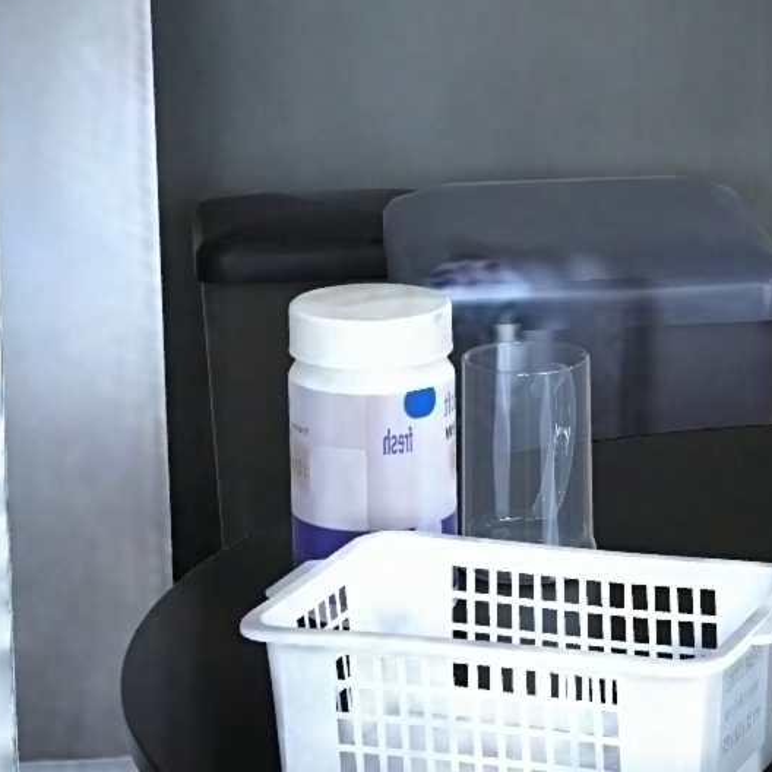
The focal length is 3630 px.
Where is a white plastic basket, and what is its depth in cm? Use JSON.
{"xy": [402, 698], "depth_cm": 203.8}
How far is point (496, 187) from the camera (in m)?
3.984
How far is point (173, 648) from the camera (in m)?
2.342
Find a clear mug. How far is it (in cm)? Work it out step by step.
Pixel: (538, 486)
Opposite edges: (462, 445), (590, 445)
Apparent span = 590 − 462 = 128 px
Real span ≈ 8.7 cm
Distance from the camera = focal length × real span / apparent span = 3630 × 8.7 / 128 = 246.7 cm
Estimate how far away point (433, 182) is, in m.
4.396
